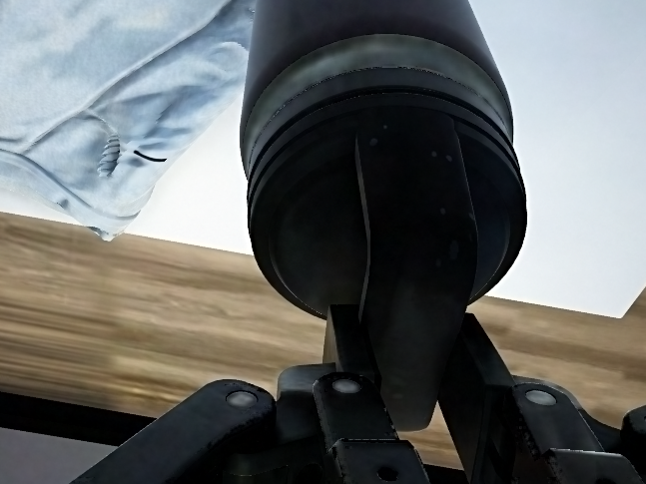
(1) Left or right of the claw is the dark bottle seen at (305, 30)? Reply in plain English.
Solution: Left, judging by the image.
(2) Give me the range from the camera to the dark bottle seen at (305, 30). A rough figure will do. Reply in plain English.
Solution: The camera is 8 in from the dark bottle seen at (305, 30).
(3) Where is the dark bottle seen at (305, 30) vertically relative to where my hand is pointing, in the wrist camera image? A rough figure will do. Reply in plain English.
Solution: Estimate: 3 in up.
